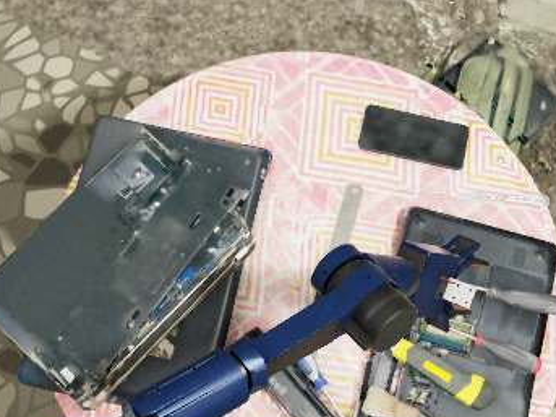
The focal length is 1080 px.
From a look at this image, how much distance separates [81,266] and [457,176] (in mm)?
561

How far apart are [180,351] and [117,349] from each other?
0.284 feet

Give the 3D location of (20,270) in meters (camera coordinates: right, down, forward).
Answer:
(-0.348, 0.083, 1.474)

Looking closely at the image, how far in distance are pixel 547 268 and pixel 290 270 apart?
36.3 centimetres

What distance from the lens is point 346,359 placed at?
150.1cm

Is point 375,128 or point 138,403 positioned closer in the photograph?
point 138,403

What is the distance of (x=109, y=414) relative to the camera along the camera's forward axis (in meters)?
1.47

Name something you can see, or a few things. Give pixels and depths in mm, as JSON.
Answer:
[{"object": "black phone", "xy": [441, 150], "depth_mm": 1597}, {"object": "dark grey disassembled laptop", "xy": [83, 318], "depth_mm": 1453}, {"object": "black laptop battery", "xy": [284, 388], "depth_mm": 1464}]

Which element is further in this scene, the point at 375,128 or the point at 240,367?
the point at 375,128

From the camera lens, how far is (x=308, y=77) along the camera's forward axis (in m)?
1.64

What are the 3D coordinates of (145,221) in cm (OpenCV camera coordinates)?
(-18.4, 1.8, 149.9)

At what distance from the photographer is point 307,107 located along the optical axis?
1.62 metres

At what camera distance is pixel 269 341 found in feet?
3.47

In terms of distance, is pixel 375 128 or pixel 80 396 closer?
pixel 80 396

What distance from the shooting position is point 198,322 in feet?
4.87

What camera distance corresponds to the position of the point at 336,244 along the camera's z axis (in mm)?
1553

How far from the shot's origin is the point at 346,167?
62.77 inches

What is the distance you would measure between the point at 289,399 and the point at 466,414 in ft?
0.78
